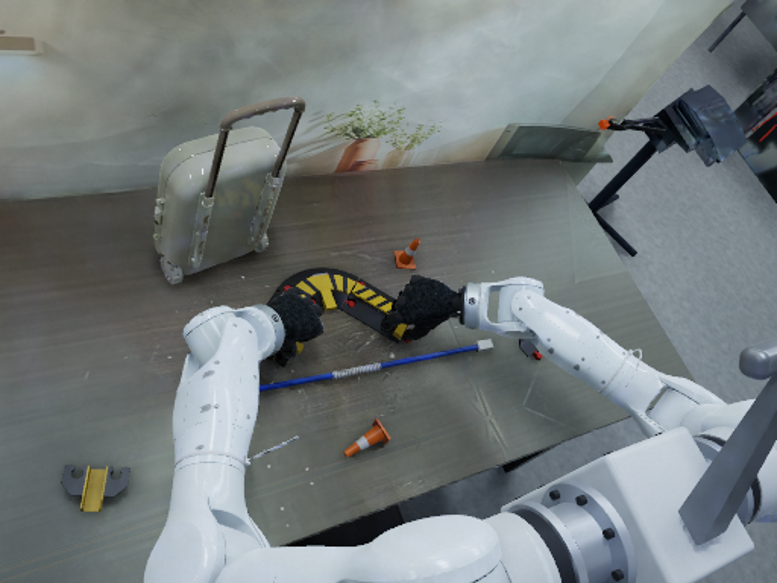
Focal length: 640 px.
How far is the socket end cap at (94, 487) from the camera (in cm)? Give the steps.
True span ≈ 5.9 cm
Edge pixels: (94, 511), (95, 469)
Span in the image = √((95 − 94)² + (511 − 469)²) = 42 px
Depth = focal length × true span / span in the image = 640 × 5.9 / 42 = 89.9 cm
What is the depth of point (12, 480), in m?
0.908
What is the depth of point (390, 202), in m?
1.429
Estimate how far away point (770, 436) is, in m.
0.516
